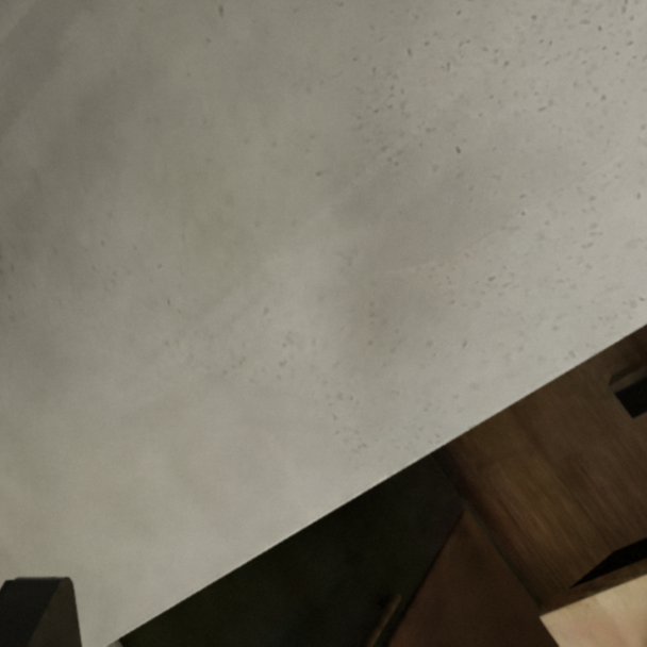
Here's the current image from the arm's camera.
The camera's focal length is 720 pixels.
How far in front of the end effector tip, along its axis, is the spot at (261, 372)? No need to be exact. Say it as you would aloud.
thirty-nine centimetres
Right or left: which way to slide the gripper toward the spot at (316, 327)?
left
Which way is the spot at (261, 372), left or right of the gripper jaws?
left
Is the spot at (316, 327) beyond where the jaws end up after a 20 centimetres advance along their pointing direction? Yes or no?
yes
